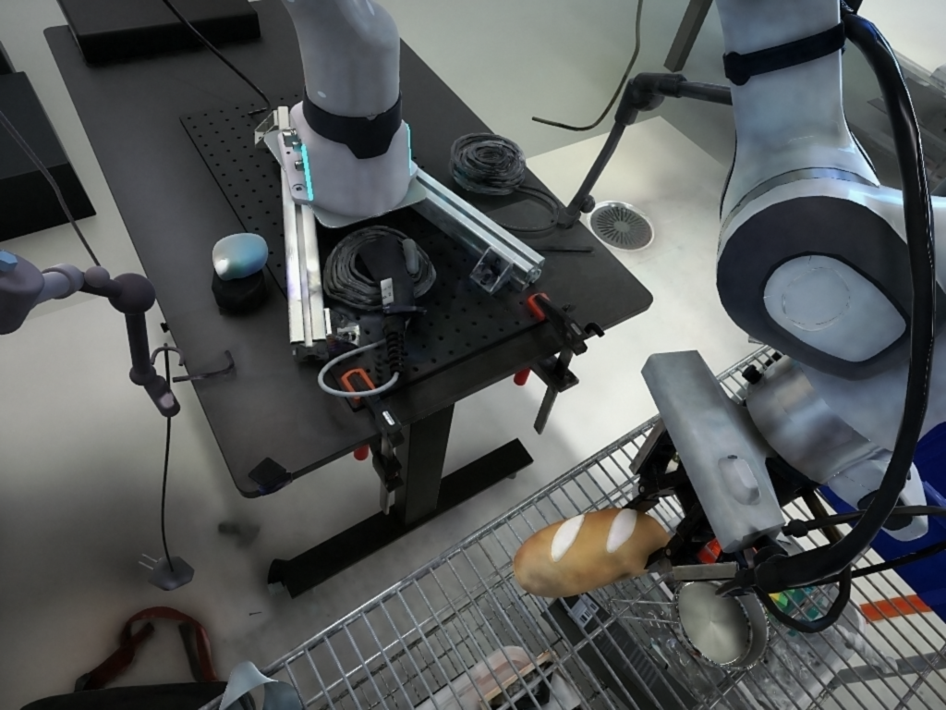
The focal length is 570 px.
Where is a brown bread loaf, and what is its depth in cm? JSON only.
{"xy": [603, 536], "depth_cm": 48.5}
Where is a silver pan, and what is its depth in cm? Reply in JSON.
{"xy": [727, 642], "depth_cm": 59.4}
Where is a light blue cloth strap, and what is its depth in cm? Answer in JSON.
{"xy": [276, 692], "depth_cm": 51.6}
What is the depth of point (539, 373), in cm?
81.8
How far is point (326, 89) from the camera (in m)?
0.636
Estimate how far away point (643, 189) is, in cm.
220.2
